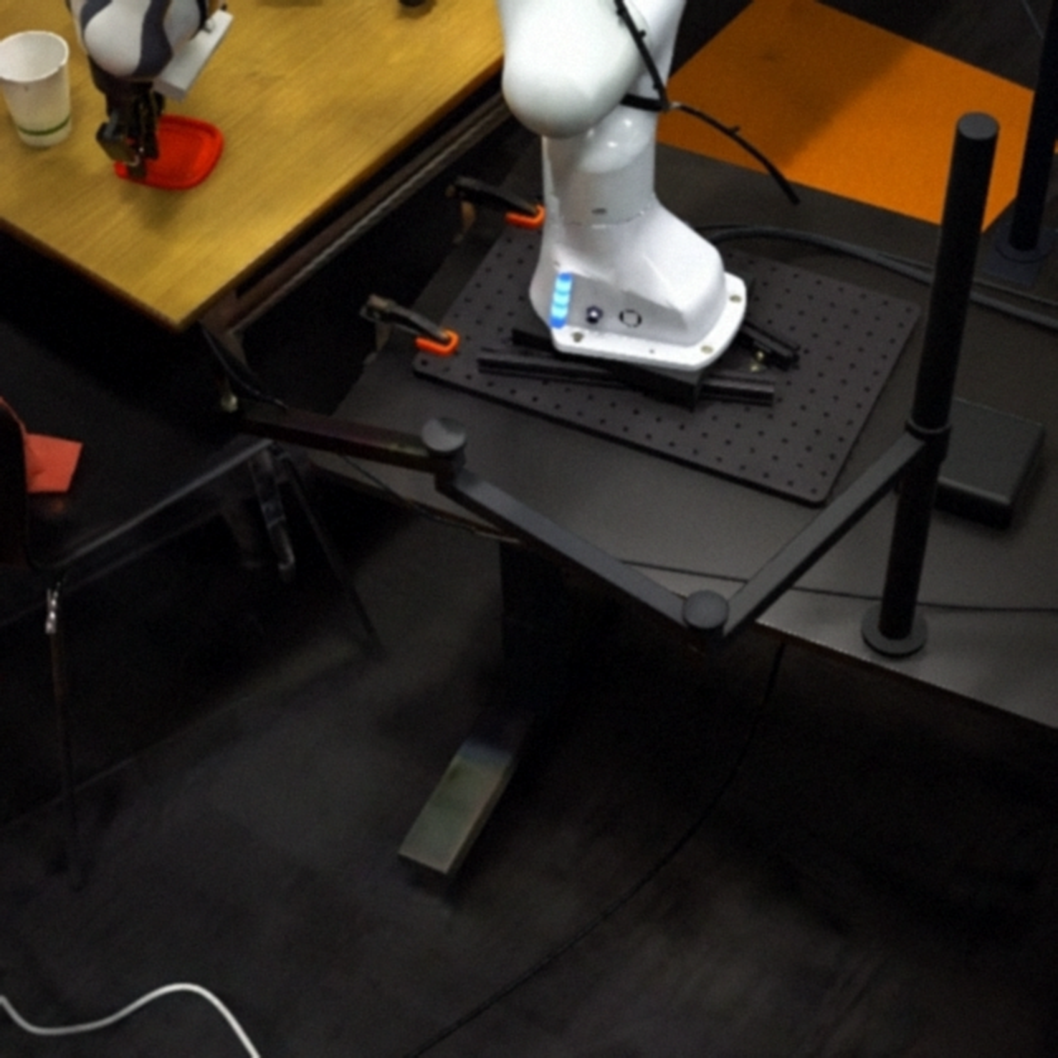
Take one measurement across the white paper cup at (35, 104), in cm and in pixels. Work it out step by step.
Actual size ≈ 12.8 cm
Edges: (32, 31), (38, 145)
Size in pixels = sqrt((38 - 32)^2 + (145 - 31)^2) = 114 px
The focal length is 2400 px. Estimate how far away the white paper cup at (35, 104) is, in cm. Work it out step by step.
Depth = focal length * actual size / size in pixels = 2400 * 12.8 / 114 = 269.5 cm
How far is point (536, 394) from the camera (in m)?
2.456
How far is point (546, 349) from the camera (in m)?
2.457
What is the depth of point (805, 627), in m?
2.266
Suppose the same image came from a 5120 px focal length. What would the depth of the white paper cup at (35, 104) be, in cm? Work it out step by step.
Depth = focal length * actual size / size in pixels = 5120 * 12.8 / 114 = 574.9 cm
